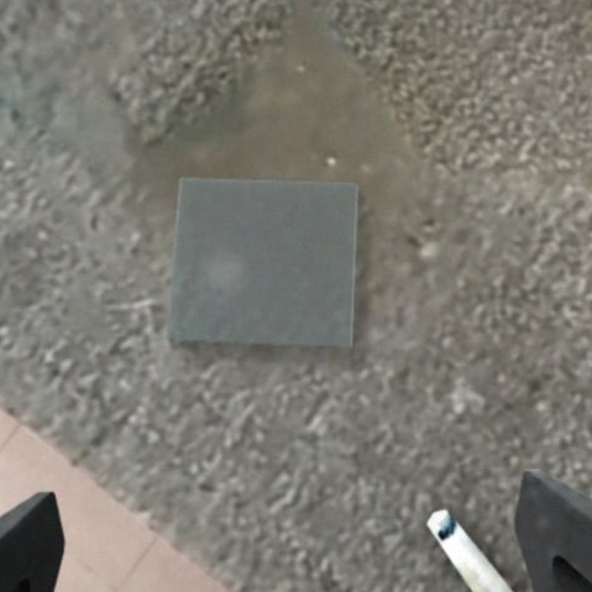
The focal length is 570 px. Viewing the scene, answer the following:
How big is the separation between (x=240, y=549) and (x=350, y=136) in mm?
159

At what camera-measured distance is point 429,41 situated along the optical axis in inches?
8.92

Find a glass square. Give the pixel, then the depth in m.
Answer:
[281,236], 0.213 m

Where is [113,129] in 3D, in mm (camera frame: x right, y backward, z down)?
(-72, -222, -65)

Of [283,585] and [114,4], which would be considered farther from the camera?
[114,4]

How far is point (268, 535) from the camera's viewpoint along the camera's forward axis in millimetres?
207

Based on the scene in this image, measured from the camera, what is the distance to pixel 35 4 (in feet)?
0.746

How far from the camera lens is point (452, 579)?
20.6 centimetres

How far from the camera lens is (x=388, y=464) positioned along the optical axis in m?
0.210

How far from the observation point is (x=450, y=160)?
0.222m

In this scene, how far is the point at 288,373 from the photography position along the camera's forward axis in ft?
0.699

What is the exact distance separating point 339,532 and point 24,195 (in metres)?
0.173

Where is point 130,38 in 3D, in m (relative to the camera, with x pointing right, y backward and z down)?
(-0.066, -0.226, -0.102)

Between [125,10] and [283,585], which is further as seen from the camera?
[125,10]

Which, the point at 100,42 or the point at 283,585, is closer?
the point at 283,585

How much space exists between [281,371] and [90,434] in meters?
0.074

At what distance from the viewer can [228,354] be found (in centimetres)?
21.4

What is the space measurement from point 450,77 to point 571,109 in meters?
0.048
